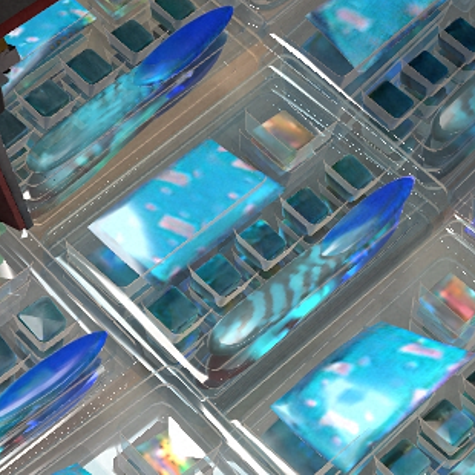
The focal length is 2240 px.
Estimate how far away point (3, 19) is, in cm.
90.3
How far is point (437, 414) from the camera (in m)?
0.943
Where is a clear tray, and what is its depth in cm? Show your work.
Position in the image: (299, 135)
Endpoints: (176, 131), (323, 309)
Size in pixels = sqrt((323 - 176)^2 + (309 - 131)^2) = 231 px
True size: about 10.7 cm
Distance from the camera = focal length * true size / size in pixels = 2240 * 10.7 / 231 = 103.8 cm
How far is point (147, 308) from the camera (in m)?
0.965
